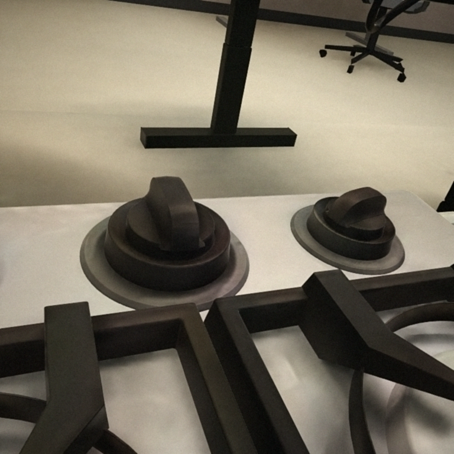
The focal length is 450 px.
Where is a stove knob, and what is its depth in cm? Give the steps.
Position in the image: (370, 239)
Opposite edges: (341, 195), (360, 260)
Size in pixels = √((360 − 341)² + (260 − 195)²) = 68 px
Physical size ≈ 2.7 cm
Distance from the camera = focal length × physical size / size in pixels = 450 × 2.7 / 68 = 17.9 cm
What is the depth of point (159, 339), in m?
0.124
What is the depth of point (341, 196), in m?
0.179
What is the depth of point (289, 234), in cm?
18.7
